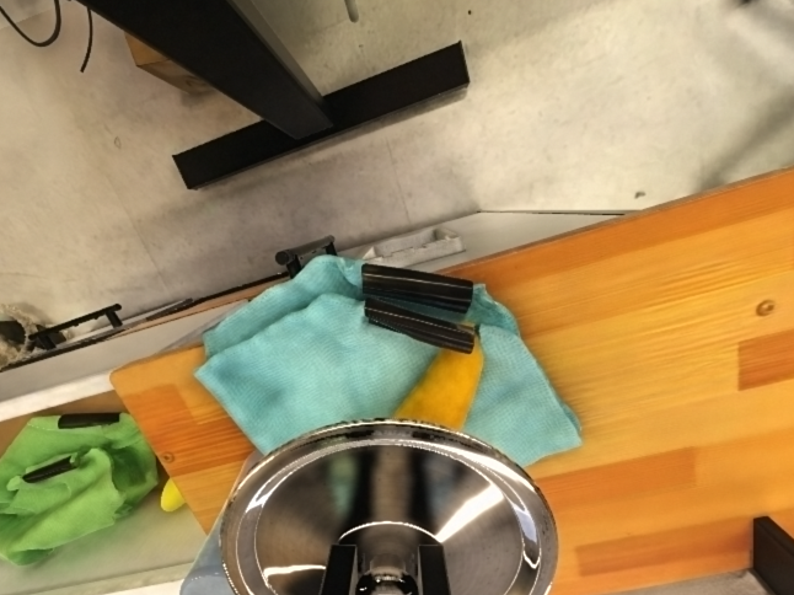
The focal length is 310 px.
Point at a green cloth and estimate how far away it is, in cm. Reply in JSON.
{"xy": [60, 455], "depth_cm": 29.3}
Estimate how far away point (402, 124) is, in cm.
64.6
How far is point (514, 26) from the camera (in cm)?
59.2
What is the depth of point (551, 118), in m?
0.63
